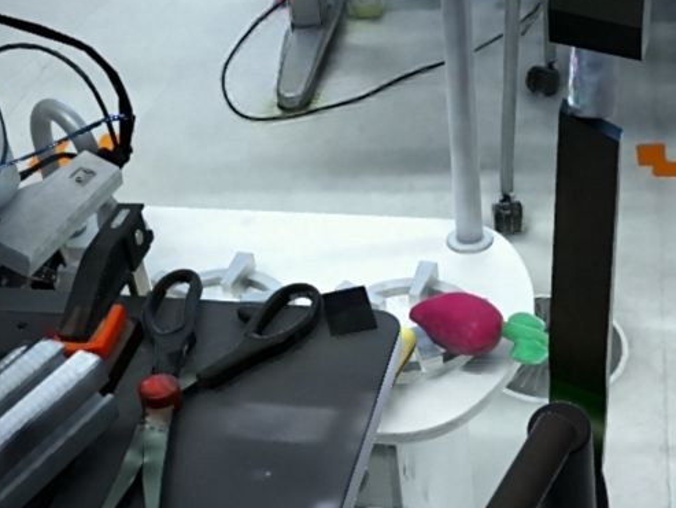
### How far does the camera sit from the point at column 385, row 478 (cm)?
Roughly 102.3 centimeters.

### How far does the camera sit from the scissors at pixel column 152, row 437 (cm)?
Roughly 61.3 centimeters.

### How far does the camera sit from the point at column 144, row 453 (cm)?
Roughly 60.4 centimeters.

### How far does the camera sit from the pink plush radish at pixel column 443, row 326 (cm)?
Roughly 100.7 centimeters.

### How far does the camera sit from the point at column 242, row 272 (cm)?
Roughly 114.9 centimeters.

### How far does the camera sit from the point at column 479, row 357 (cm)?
Roughly 104.9 centimeters.

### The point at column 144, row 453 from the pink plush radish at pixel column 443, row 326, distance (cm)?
Roughly 44.1 centimeters.

